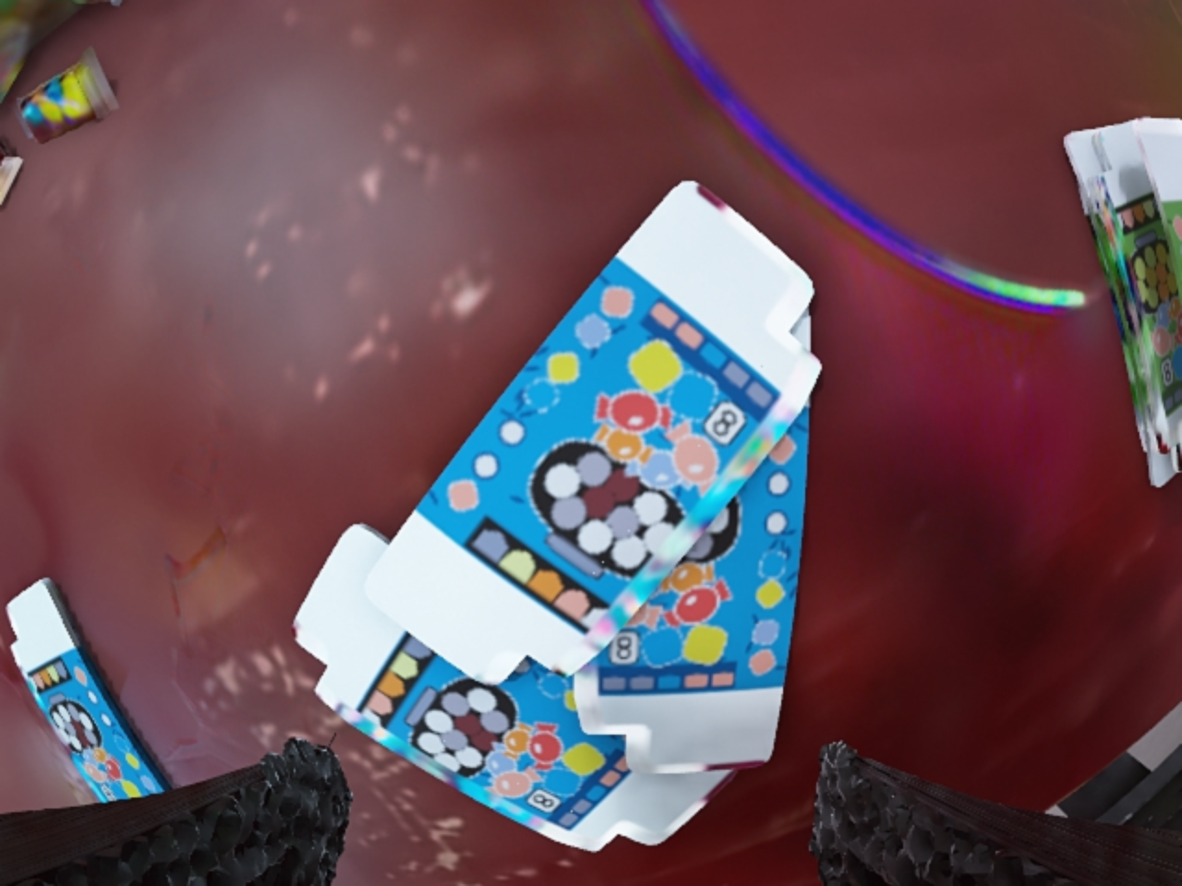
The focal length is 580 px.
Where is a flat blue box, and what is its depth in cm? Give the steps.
Pixel: (577, 475)
Opposite edges: (515, 376), (705, 529)
Size in pixels = √((705 − 515)² + (529 − 376)²) = 244 px
Actual size ≈ 5.9 cm
Depth = focal length × actual size ÷ size in pixels = 580 × 5.9 ÷ 244 = 14.0 cm
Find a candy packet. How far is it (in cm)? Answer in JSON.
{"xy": [74, 98], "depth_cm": 11.7}
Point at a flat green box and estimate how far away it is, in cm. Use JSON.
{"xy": [1158, 469], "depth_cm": 14.2}
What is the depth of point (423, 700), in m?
0.151
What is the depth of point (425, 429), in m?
0.144
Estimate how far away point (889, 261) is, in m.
0.139
